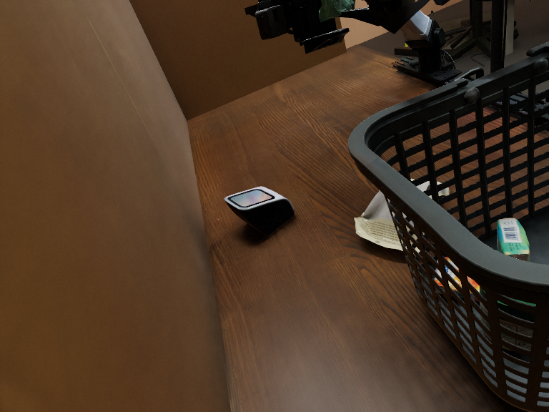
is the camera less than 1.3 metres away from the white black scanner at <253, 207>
yes
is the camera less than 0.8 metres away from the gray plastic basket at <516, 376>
yes
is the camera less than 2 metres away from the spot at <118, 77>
yes
